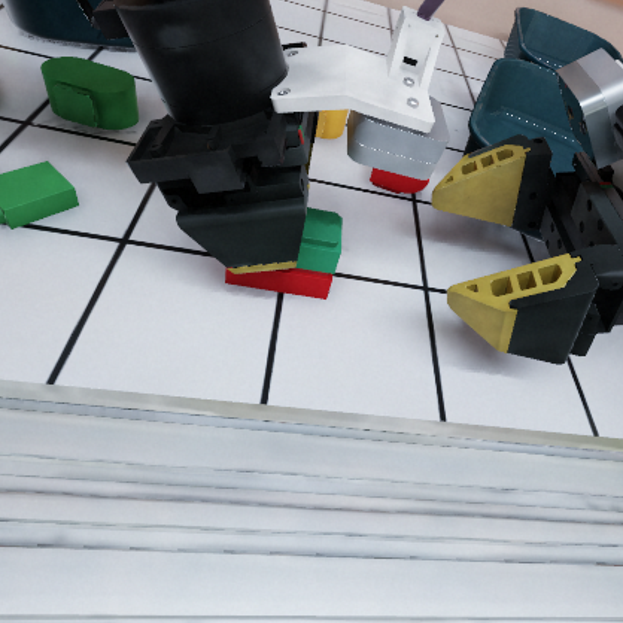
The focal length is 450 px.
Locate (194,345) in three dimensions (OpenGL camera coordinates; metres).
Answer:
(-0.061, -0.016, -0.264)

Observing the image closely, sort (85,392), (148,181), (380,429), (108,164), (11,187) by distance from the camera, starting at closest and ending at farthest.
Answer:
(148,181)
(85,392)
(380,429)
(11,187)
(108,164)

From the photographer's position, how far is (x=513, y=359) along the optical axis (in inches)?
11.37

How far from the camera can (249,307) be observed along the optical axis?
11.16 inches

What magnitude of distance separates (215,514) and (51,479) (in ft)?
0.26

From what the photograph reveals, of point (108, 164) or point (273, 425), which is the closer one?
point (273, 425)

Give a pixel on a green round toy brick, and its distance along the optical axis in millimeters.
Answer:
[106,105], 346 millimeters

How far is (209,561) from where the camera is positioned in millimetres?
208

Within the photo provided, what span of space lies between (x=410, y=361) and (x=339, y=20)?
1.795 feet

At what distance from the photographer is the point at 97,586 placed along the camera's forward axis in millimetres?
199

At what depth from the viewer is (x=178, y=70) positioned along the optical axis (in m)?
0.17

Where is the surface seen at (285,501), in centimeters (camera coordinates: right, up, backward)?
(-1.0, -9.3, -24.2)

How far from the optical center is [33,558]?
203 mm

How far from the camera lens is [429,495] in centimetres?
26.2

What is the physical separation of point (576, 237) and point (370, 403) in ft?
0.50

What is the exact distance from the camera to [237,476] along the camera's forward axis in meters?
0.26

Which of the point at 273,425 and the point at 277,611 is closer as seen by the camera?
the point at 277,611

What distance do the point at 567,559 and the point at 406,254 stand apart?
20.7 centimetres
